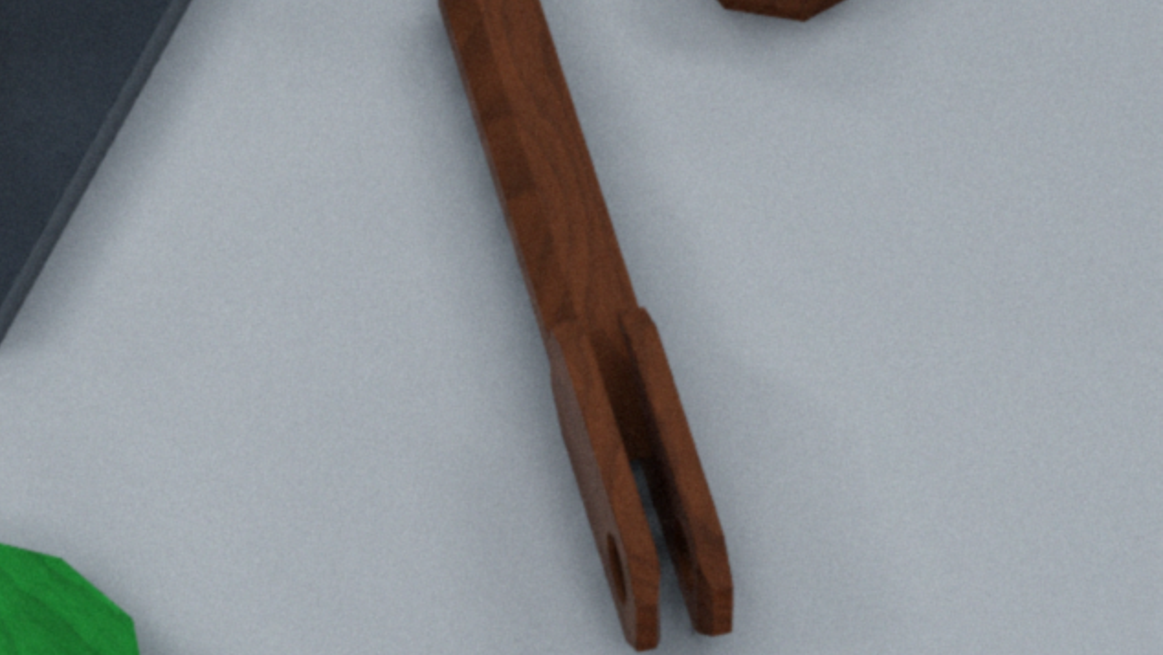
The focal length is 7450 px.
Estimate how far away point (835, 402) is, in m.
1.242
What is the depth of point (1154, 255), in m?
1.257
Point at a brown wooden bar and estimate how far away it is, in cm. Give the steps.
Pixel: (538, 175)
Endpoints: (532, 309), (630, 279)
Span in pixels = √((630 − 532)² + (309 − 279)²) = 102 px
Actual span ≈ 1.7 cm
Depth = focal length × actual span ÷ span in pixels = 7450 × 1.7 ÷ 102 = 124.2 cm
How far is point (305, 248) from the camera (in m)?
1.263
